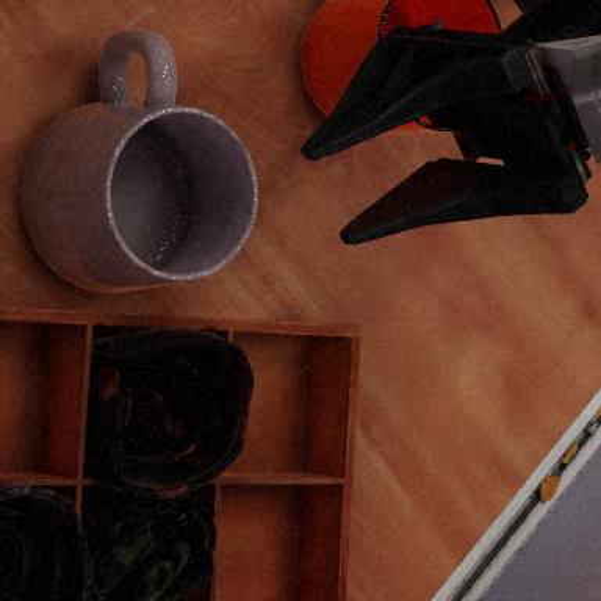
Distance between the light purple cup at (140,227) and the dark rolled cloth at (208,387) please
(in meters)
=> 0.10 metres
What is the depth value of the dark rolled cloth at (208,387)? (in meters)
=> 1.20 metres
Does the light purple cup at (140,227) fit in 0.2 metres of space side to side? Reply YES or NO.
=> YES
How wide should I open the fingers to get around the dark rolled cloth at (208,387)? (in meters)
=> 0.08 metres
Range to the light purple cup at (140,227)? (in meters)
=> 1.22 metres
